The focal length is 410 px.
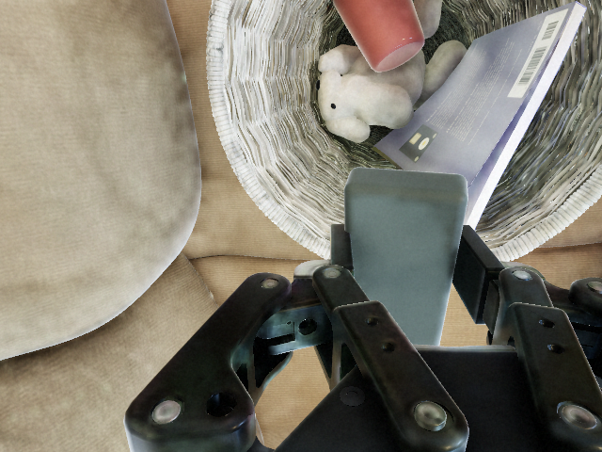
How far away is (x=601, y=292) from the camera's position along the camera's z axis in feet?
0.37

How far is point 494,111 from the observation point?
11.84 inches

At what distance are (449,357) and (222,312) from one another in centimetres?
5.6

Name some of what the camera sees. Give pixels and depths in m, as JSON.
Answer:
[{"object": "purple book", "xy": [488, 125], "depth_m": 0.299}]

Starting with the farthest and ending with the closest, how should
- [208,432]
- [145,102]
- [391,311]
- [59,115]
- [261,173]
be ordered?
1. [145,102]
2. [59,115]
3. [261,173]
4. [391,311]
5. [208,432]

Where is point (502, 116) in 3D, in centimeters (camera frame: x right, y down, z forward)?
(13.8, -7.5, 27.9)

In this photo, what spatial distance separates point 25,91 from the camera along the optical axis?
1.032 ft

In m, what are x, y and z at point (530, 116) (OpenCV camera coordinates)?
(0.145, -0.069, 0.258)

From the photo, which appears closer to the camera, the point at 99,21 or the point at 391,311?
the point at 391,311

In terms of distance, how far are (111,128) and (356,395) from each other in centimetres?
36.6

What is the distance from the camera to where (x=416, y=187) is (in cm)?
13.8

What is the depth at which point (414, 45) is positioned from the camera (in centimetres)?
39.0

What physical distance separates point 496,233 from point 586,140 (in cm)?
8.5

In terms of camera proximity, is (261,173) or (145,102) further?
(145,102)

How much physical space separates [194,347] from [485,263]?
0.09 metres

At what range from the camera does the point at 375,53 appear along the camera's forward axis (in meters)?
0.39

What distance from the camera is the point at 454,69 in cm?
45.8

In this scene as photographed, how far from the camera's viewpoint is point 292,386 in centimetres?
66.9
